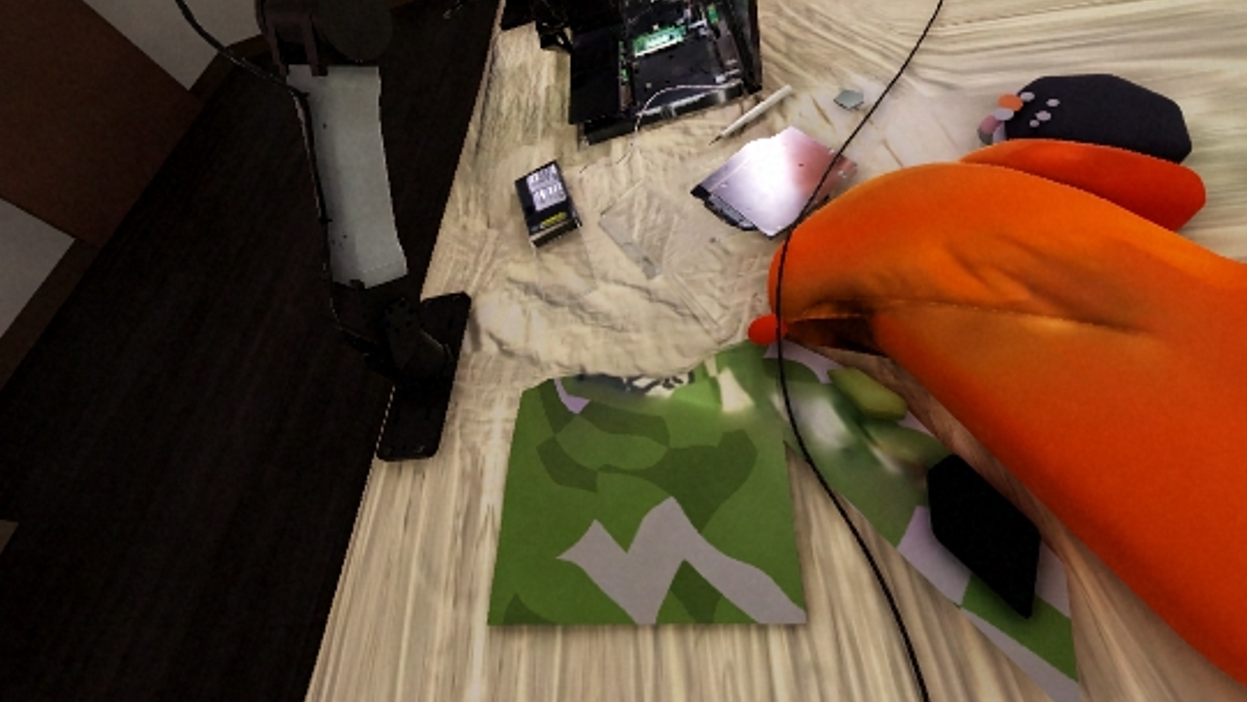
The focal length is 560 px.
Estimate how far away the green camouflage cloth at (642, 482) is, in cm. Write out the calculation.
Actual size: about 26.0 cm
Opposite edges: (505, 484), (789, 481)
Size in pixels = sqrt((789 - 505)^2 + (484 - 481)^2) = 284 px
Distance from the camera = focal length * actual size / size in pixels = 560 * 26.0 / 284 = 51.3 cm
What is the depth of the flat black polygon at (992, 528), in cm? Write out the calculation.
Actual size: about 5.3 cm
Opposite edges: (961, 563), (1013, 506)
Size in pixels = sqrt((1013 - 961)^2 + (563 - 506)^2) = 77 px
Distance from the camera = focal length * actual size / size in pixels = 560 * 5.3 / 77 = 38.5 cm
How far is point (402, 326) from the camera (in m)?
0.55
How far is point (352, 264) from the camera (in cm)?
50.9
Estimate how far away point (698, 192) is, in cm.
66.6
